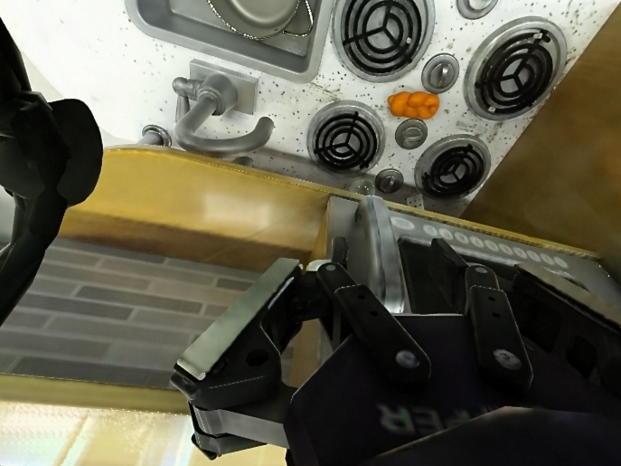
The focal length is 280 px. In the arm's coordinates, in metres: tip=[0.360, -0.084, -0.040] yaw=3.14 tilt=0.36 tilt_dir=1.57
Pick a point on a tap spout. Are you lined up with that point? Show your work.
Tap spout: at (253, 140)
Going straight down, the gripper lands at: (381, 214)
Gap right in the picture ≈ -0.121 m
Gap up in the picture ≈ -0.007 m (as if seen from straight overhead; perspective puts the point's pixel above the landing spot)
Picture right, in the arm's axes = (cos(yaw), sin(yaw)) = (cos(3.14), sin(3.14)) = (-1.000, 0.002)
Picture up, in the arm's axes = (-sin(yaw), cos(yaw)) = (-0.002, -1.000)
Move = gap right × picture right + gap up × picture up = -0.121 × (-1.000, 0.002) + (-0.007) × (-0.002, -1.000) = (0.121, 0.007) m
Target = tip + move = (0.360, -0.084) + (0.121, 0.007) = (0.481, -0.077) m
Length of the move = √(0.121² + 0.007²) = 0.121 m
Lined up (within 0.02 m)? 0.121 ≥ 0.02, so no
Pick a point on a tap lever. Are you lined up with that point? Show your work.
Tap lever: at (182, 85)
Going straight down, the gripper lands at: (381, 214)
Gap right in the picture ≈ -0.241 m
Gap up in the picture ≈ 0.012 m
Picture right, in the arm's axes = (cos(yaw), sin(yaw)) = (cos(3.14), sin(3.14)) = (-1.000, 0.002)
Picture up, in the arm's axes = (-sin(yaw), cos(yaw)) = (-0.002, -1.000)
Move = gap right × picture right + gap up × picture up = -0.241 × (-1.000, 0.002) + 0.012 × (-0.002, -1.000) = (0.241, -0.012) m
Target = tip + move = (0.360, -0.084) + (0.241, -0.012) = (0.601, -0.096) m
Length of the move = √(0.241² + (-0.012)²) = 0.241 m
Lined up (within 0.02 m)? 0.241 ≥ 0.02, so no
